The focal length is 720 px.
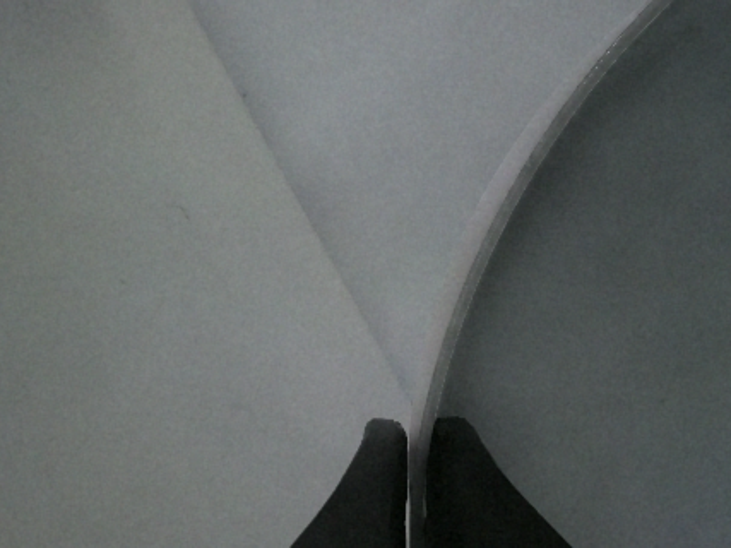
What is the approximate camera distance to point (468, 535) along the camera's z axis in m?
0.080

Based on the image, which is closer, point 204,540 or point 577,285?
point 577,285

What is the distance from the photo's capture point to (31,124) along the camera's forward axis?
32.8 centimetres

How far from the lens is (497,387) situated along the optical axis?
0.414 ft

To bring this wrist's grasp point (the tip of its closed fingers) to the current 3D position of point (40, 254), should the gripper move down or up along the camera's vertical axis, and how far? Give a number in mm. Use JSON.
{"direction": "up", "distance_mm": 41}

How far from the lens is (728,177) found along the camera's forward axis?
0.131 m

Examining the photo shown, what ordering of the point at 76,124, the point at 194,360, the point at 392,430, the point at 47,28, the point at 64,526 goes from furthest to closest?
1. the point at 47,28
2. the point at 76,124
3. the point at 194,360
4. the point at 64,526
5. the point at 392,430

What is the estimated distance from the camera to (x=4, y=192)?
291 millimetres

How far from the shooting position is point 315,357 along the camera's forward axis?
1.278 feet

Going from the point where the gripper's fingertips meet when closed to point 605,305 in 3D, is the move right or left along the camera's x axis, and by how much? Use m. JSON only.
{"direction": "right", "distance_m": 0.035}

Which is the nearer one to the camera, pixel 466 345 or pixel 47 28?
pixel 466 345

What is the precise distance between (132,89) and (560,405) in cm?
34.8

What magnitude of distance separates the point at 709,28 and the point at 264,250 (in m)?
0.316

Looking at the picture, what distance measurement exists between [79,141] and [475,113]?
0.708ft

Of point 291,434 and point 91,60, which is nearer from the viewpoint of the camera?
point 291,434

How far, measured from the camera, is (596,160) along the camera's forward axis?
4.72 inches

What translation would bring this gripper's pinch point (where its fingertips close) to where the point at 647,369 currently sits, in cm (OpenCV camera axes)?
(4.6, -1.5, 2.1)

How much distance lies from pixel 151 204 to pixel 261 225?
0.082 m

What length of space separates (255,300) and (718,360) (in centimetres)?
26.7

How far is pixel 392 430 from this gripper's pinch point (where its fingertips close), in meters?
0.014

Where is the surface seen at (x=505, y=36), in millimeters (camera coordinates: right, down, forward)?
(80, -135, 412)

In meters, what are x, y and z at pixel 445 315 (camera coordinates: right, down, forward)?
(0.011, 0.006, 0.102)

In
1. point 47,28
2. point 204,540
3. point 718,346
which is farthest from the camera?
point 47,28

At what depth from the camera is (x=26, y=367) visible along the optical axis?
0.251 m

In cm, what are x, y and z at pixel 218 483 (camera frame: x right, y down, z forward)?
(-5.8, 8.3, 28.6)

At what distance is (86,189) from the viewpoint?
33.0 centimetres

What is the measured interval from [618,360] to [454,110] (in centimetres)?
31.4
